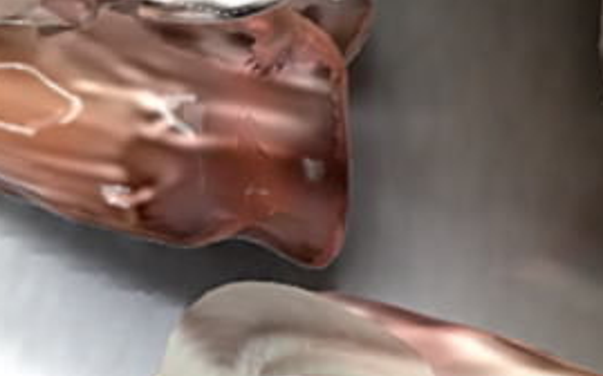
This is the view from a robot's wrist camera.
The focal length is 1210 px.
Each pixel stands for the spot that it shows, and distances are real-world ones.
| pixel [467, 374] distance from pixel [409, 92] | 8.4 in. |
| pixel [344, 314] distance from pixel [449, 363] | 1.8 in. |
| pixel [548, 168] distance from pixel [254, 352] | 10.3 in. |
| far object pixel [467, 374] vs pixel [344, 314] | Pixel [467, 374]. |
